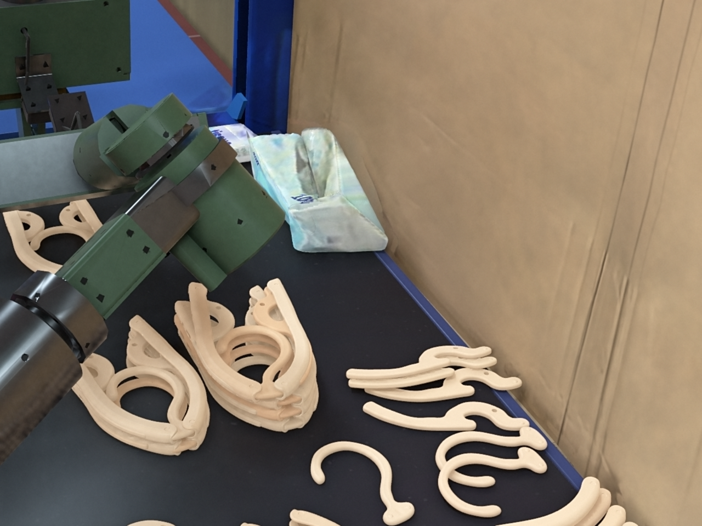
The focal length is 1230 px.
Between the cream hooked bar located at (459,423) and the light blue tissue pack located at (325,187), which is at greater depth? the light blue tissue pack
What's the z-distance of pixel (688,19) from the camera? around 65.7 cm
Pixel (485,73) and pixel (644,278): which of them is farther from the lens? pixel (485,73)
